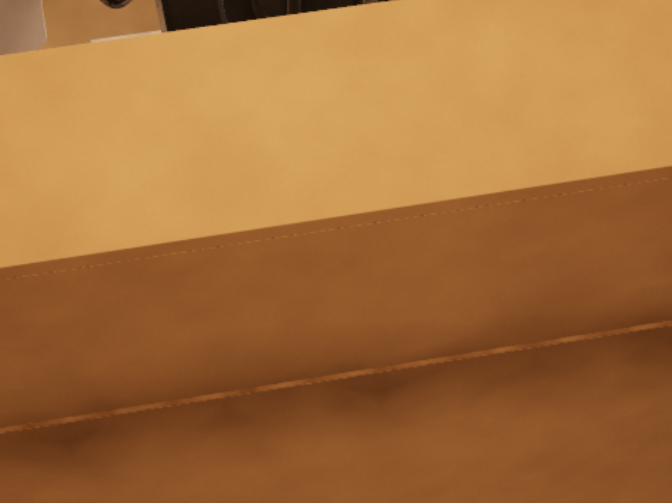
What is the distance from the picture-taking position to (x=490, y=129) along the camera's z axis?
0.904m

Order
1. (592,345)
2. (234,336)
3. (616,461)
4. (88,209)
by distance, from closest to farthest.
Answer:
1. (88,209)
2. (234,336)
3. (592,345)
4. (616,461)

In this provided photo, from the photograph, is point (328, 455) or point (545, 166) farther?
point (328, 455)

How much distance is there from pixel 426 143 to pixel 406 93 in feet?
0.092

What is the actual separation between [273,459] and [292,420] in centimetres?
3.9

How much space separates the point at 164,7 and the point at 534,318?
226 mm

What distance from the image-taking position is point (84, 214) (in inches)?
34.48

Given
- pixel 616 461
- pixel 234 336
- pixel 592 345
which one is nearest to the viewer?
pixel 234 336

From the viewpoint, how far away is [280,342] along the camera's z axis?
0.954m

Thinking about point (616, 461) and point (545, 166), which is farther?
point (616, 461)

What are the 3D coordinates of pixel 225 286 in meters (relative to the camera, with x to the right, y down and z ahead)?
(-0.048, 0.015, 0.905)

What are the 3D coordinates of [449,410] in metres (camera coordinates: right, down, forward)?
(0.056, 0.079, 1.035)

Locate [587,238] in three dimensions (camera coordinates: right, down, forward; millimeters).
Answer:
(112, -6, 931)

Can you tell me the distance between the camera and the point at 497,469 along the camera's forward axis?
110.0cm

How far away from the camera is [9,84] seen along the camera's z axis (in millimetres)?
913

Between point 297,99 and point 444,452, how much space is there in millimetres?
245

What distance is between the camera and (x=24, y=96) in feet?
2.984

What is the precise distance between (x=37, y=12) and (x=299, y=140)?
0.238 meters

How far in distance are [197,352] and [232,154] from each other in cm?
10.4

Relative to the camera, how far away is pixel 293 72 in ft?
3.017

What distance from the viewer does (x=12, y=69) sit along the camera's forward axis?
91.7 cm

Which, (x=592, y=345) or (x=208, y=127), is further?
(x=592, y=345)

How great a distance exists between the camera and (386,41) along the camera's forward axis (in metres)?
0.930
